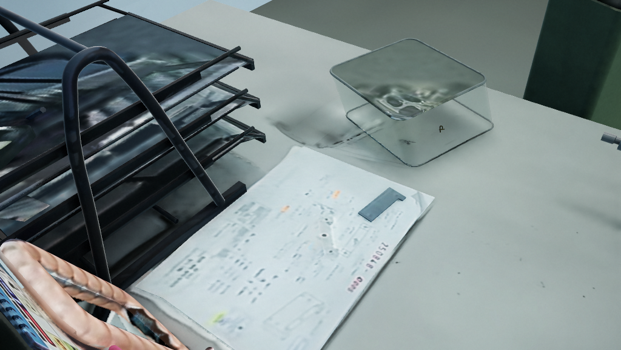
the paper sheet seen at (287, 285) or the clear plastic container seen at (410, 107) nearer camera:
paper sheet
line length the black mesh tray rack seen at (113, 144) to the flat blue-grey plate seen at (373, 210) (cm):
33
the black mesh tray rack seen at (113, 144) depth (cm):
58
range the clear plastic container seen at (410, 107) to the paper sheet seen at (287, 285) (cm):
29
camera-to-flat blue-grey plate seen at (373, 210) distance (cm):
64
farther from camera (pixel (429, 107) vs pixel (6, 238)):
pixel (429, 107)
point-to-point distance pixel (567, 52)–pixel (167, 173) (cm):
67
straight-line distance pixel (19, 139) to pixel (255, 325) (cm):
30
